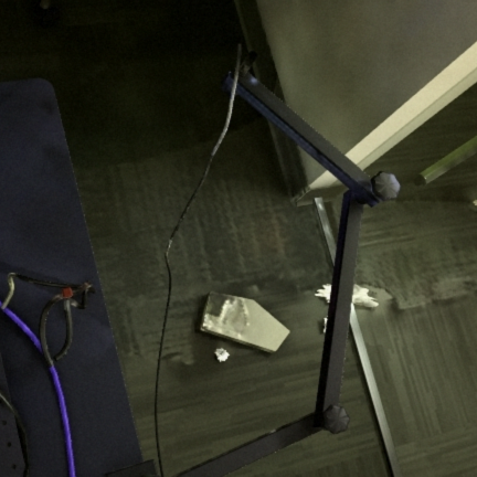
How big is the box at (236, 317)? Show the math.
True size: about 21.8 cm
Edges: (204, 307), (288, 334)
Apparent size = sqrt((288 - 204)^2 + (334 - 307)^2) = 88 px
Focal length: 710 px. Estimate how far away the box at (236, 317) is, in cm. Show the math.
Distance from the camera = focal length * true size / apparent size = 710 * 21.8 / 88 = 175.9 cm
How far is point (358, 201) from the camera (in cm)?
87.1
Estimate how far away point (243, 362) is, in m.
1.719
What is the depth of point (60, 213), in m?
0.927
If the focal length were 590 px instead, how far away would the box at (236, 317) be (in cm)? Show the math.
Distance from the camera = focal length * true size / apparent size = 590 * 21.8 / 88 = 146.2 cm
